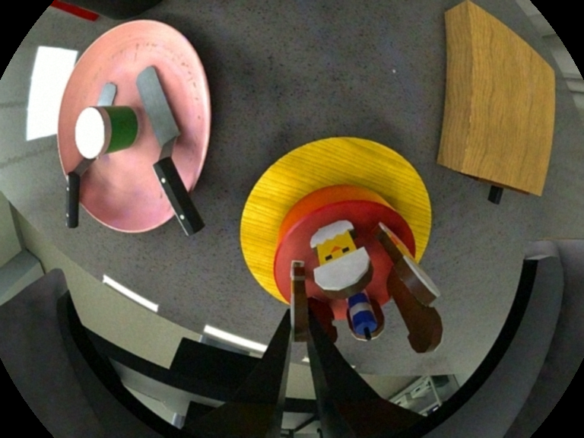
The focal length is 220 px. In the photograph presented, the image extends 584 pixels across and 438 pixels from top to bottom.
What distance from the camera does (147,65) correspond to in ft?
0.517

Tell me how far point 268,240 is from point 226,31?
0.666ft

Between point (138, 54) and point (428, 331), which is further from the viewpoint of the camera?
point (138, 54)

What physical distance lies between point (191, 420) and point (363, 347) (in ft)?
1.113

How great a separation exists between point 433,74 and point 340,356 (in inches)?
10.11

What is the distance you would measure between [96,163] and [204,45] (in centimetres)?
19.3

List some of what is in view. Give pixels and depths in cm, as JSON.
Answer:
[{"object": "candle", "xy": [363, 319], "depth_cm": 10.1}, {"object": "utensil", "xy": [153, 109], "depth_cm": 17.3}, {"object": "tin", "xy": [105, 121], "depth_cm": 12.7}]

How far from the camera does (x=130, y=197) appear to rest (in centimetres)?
21.6

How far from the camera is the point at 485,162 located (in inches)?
6.08

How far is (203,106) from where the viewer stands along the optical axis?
0.561 ft

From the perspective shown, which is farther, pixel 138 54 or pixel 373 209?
pixel 138 54

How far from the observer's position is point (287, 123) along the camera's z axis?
0.193m

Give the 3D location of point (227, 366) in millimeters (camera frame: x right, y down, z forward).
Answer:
(-157, 361, 446)

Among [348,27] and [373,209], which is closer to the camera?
[373,209]

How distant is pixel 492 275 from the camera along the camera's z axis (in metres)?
0.273

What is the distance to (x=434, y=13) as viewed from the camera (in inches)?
5.15

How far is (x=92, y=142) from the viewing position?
5.16 inches

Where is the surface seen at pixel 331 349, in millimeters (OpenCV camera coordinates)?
(16, 53, 78)
